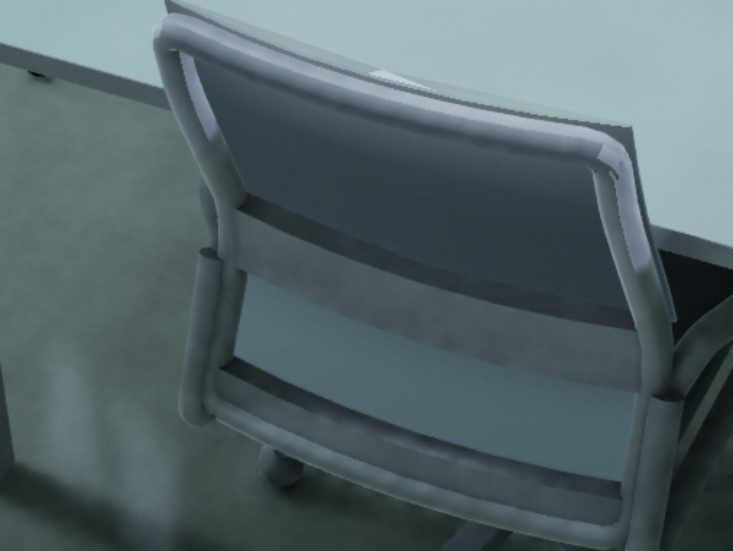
[request] What is the distance between the camera and the point at (104, 112)? Use metres. Answer in JSON.
[reply] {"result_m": 3.63}
[request] Please give distance of the point at (557, 126) from the point at (171, 116). Use metres. Answer in JSON.
[reply] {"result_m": 1.52}
[request] What's the depth of the chair near (541, 313) in this frame? Use metres. Answer in JSON.
[reply] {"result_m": 2.42}
